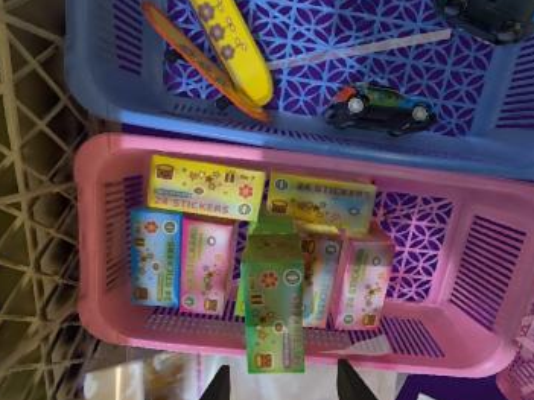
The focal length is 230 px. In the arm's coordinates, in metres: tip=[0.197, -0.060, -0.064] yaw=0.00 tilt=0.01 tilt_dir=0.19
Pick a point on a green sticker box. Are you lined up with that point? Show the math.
Green sticker box: at (268, 342)
Spot straight below the gripper: (281, 320)
Offset right in the image ≈ -0.007 m
Offset up in the image ≈ -0.013 m
Image right, in the arm's axes = (cos(yaw), sin(yaw)) = (cos(0.00), sin(0.00)) = (1.000, 0.000)
Image up, in the arm's axes = (-sin(yaw), cos(yaw)) = (0.000, 1.000)
Move = offset right × image right + offset up × image up = -0.007 × (1.000, 0.000) + (-0.013) × (0.000, 1.000) = (-0.007, -0.013) m
New position = tip + move = (0.197, -0.060) + (-0.007, -0.013) = (0.190, -0.073) m
Length of the move = √((-0.007)² + (-0.013)²) = 0.015 m
Lined up (within 0.02 m)? 0.015 < 0.02, so yes
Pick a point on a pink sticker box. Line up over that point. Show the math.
Pink sticker box: at (197, 265)
Spot straight below the gripper: (281, 320)
Offset right in the image ≈ -0.053 m
Offset up in the image ≈ 0.012 m
Image right, in the arm's axes = (cos(yaw), sin(yaw)) = (cos(0.00), sin(0.00)) = (1.000, 0.000)
Image up, in the arm's axes = (-sin(yaw), cos(yaw)) = (0.000, 1.000)
Move = offset right × image right + offset up × image up = -0.053 × (1.000, 0.000) + 0.012 × (0.000, 1.000) = (-0.053, 0.012) m
New position = tip + move = (0.197, -0.060) + (-0.053, 0.012) = (0.144, -0.048) m
Length of the move = √((-0.053)² + 0.012²) = 0.054 m
Lined up to begin with (within 0.02 m)? 0.054 ≥ 0.02, so no
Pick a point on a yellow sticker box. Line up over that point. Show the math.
Yellow sticker box: at (344, 200)
Spot straight below the gripper: (281, 320)
Offset right in the image ≈ 0.039 m
Offset up in the image ≈ 0.054 m
Image right, in the arm's axes = (cos(yaw), sin(yaw)) = (cos(0.00), sin(0.00)) = (1.000, 0.000)
Image up, in the arm's axes = (-sin(yaw), cos(yaw)) = (0.000, 1.000)
Move = offset right × image right + offset up × image up = 0.039 × (1.000, 0.000) + 0.054 × (0.000, 1.000) = (0.039, 0.054) m
New position = tip + move = (0.197, -0.060) + (0.039, 0.054) = (0.236, -0.006) m
Length of the move = √(0.039² + 0.054²) = 0.067 m
Lined up to begin with (within 0.02 m)? 0.067 ≥ 0.02, so no
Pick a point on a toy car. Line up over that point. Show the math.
Toy car: at (353, 107)
Spot straight below the gripper: (281, 320)
Offset right in the image ≈ 0.042 m
Offset up in the image ≈ 0.109 m
Image right, in the arm's axes = (cos(yaw), sin(yaw)) = (cos(0.00), sin(0.00)) = (1.000, 0.000)
Image up, in the arm's axes = (-sin(yaw), cos(yaw)) = (0.000, 1.000)
Move = offset right × image right + offset up × image up = 0.042 × (1.000, 0.000) + 0.109 × (0.000, 1.000) = (0.042, 0.109) m
New position = tip + move = (0.197, -0.060) + (0.042, 0.109) = (0.239, 0.049) m
Length of the move = √(0.042² + 0.109²) = 0.117 m
Lined up to begin with (within 0.02 m)? 0.117 ≥ 0.02, so no
